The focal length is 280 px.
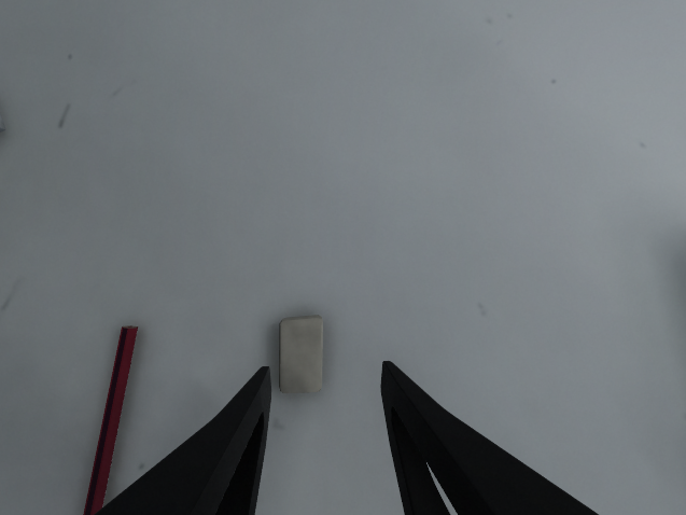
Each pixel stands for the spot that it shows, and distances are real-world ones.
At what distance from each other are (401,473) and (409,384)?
2.6cm

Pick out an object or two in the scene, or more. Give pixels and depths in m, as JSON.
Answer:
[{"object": "red pencil", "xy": [121, 369], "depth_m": 0.140}, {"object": "eraser", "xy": [293, 358], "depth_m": 0.145}]

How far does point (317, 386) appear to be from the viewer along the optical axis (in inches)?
5.72

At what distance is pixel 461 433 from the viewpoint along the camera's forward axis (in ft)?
0.214

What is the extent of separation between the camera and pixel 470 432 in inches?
2.59

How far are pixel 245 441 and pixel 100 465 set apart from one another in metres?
0.128

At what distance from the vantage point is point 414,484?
0.084 metres

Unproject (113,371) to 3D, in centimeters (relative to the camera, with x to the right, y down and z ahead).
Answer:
(-12.3, 5.9, 13.9)

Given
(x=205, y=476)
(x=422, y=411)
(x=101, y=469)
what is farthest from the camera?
(x=101, y=469)

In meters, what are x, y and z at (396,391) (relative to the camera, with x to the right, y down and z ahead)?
(0.015, 0.040, 0.089)

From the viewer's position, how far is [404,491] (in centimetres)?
8.6

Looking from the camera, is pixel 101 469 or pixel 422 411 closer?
pixel 422 411

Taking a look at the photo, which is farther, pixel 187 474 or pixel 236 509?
pixel 236 509

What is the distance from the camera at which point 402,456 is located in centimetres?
8.9

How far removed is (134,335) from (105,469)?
0.066m

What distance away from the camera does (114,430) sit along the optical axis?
13.9cm

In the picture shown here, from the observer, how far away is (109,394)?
0.138 metres

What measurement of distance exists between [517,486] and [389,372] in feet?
0.156
